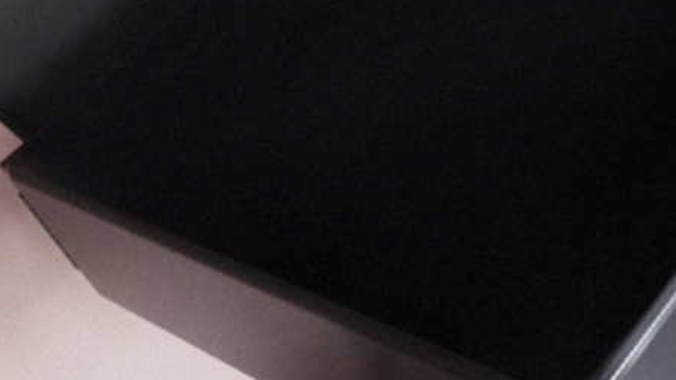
Q: How far is the point at [439, 308] from me, looking through this camera?
(a) 9.7cm
(b) 5.1cm
A: a
Q: is the point at [631, 251] closer than 6cm to the camera
(a) No
(b) Yes
A: a
Q: I need to know which of the point at [112, 373] and the point at [370, 166] is farther from the camera.
(a) the point at [370, 166]
(b) the point at [112, 373]
A: b
Q: Which is at a greater distance from the camera, the point at [201, 239] or the point at [65, 356]?
(a) the point at [201, 239]
(b) the point at [65, 356]
A: b
Q: For the log: distance between the point at [201, 239] and the point at [631, 251]?
(a) 5.2cm
(b) 10.7cm
(c) 7.5cm
(d) 15.2cm
A: a
